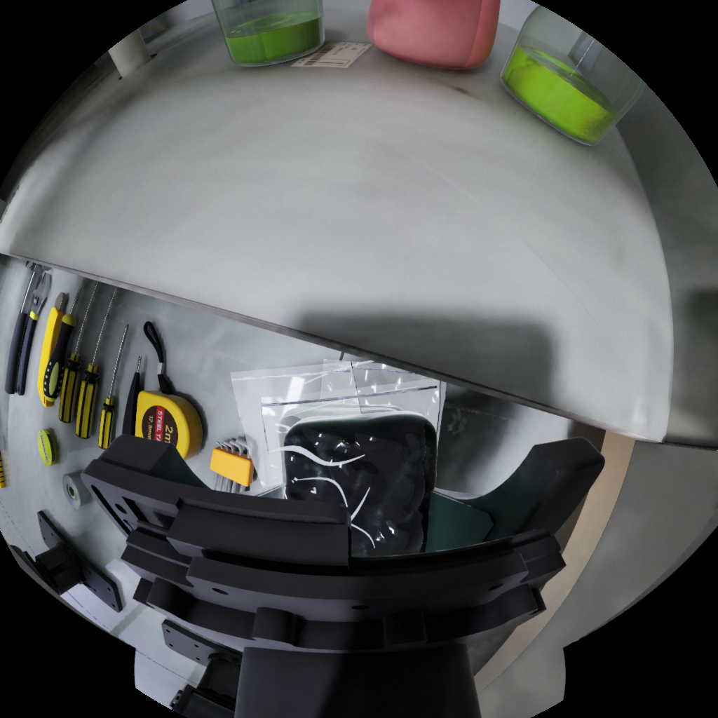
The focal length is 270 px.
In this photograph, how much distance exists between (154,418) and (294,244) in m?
0.181

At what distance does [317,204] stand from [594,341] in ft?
0.409

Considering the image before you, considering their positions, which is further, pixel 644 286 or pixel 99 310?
pixel 99 310

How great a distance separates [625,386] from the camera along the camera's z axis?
0.084 meters

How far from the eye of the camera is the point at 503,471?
0.632 ft

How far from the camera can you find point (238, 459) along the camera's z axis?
177mm

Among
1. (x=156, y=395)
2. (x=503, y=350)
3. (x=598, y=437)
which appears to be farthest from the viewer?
(x=598, y=437)

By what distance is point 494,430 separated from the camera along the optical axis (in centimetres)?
19.6

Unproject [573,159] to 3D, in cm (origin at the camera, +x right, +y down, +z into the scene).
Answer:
(13.0, -12.1, 9.7)

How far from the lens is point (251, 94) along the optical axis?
0.098 meters

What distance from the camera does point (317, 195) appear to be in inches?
3.51

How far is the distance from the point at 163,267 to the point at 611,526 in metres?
0.266

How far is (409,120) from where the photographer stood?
0.312 ft

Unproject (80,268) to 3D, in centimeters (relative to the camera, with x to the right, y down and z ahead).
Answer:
(-14.8, -4.8, 8.5)

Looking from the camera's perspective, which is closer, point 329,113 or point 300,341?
point 329,113

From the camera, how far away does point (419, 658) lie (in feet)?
0.090

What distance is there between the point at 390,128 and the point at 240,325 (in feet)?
0.561
